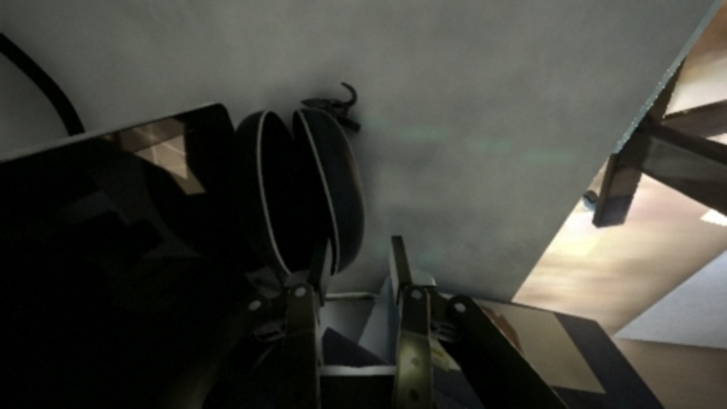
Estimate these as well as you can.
lens-to-spot at (x=594, y=48) distance: 12 cm
lens-to-black case seen at (x=280, y=198) distance: 19 cm
lens-to-spot at (x=723, y=203) distance: 40 cm
lens-to-spot at (x=303, y=277) distance: 11 cm
lens-to-spot at (x=290, y=341) distance: 8 cm
lens-to-spot at (x=506, y=244) distance: 21 cm
the spot at (x=125, y=321) z-depth: 9 cm
